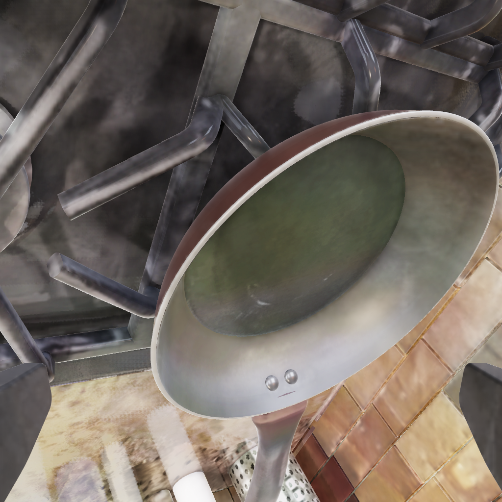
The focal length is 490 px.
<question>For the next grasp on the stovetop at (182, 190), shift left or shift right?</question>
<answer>Left.</answer>
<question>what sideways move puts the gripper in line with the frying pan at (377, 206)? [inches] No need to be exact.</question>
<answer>Right by 3 inches.</answer>
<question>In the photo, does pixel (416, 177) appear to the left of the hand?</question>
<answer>No.</answer>
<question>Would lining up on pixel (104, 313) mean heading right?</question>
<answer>No.</answer>
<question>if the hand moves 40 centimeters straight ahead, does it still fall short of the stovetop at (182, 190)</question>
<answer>No.</answer>
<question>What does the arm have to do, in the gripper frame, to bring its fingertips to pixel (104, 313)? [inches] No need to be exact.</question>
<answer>Left by 4 inches, down by 4 inches, forward by 8 inches.</answer>
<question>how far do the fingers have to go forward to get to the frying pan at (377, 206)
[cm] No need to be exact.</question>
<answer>19 centimeters.</answer>
